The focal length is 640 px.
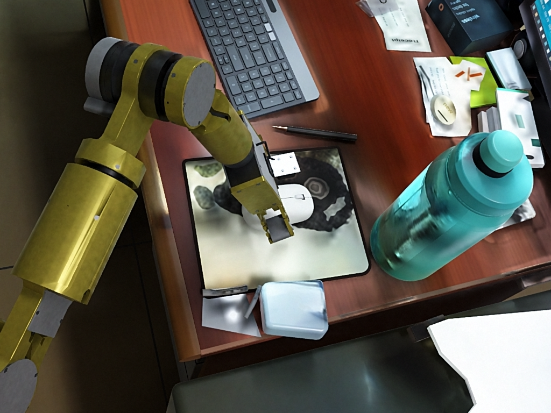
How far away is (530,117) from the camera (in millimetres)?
1025

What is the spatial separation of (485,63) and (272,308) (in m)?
0.593

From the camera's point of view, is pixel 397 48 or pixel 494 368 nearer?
pixel 494 368

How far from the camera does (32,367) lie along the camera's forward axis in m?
0.529

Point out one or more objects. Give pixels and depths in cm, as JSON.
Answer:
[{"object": "white card", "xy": [214, 310], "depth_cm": 84.8}, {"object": "dark blue box", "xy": [467, 37], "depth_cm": 107.0}, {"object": "teal water bottle", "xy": [453, 223], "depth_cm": 73.7}, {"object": "small white box", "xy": [504, 58], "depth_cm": 109.2}]

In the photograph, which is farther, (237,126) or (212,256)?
(212,256)

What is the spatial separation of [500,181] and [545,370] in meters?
0.355

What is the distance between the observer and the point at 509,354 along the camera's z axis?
89.6 cm

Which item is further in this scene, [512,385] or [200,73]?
[512,385]

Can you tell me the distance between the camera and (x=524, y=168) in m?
0.706

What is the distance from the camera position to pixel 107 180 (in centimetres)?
53.2

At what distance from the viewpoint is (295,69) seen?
1.008 m

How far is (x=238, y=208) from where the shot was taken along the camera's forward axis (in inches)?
35.90

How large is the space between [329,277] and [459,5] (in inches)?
21.17

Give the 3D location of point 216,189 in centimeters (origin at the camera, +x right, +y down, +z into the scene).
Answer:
(-8.5, -2.4, 91.8)

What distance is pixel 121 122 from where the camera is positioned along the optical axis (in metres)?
0.555

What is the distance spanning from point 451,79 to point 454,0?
5.58 inches

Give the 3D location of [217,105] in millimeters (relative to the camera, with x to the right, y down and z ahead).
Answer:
(-56, -97, 612)
